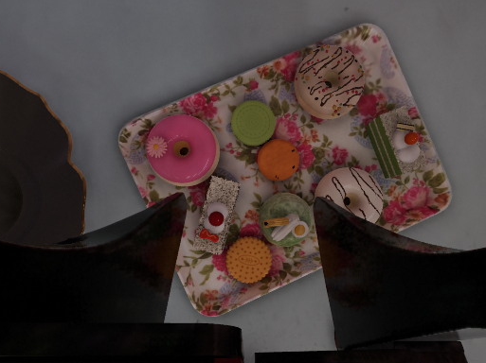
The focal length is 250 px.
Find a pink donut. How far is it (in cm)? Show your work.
Position in the image: (199, 142)
Edges: (156, 123), (209, 176)
Size in the image = √((209 − 156)² + (176 − 123)²) = 75 px
Actual size ≈ 7.0 cm
Distance from the camera = focal length × actual size ÷ size in the image = 250 × 7.0 ÷ 75 = 23.3 cm
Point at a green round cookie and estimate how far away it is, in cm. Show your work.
Position in the image: (246, 117)
Edges: (252, 100), (252, 145)
Size in the image = 145 − 100 = 45 px
Actual size ≈ 4.7 cm
Distance from the camera = focal length × actual size ÷ size in the image = 250 × 4.7 ÷ 45 = 26.1 cm
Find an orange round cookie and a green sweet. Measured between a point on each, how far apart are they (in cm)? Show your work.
Orange round cookie: pixel (243, 265), depth ≈ 26.6 cm
Green sweet: pixel (282, 217), depth ≈ 23.4 cm
Gap across the image ≈ 6.3 cm
Depth gap = 26.6 − 23.4 = 3.2 cm
Straight-line distance = √(gap across the image² + depth gap²) = √(6.3² + 3.2²) = 7.1 cm
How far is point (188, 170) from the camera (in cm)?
24.4
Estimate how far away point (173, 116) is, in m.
0.245
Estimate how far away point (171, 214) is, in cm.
12.3
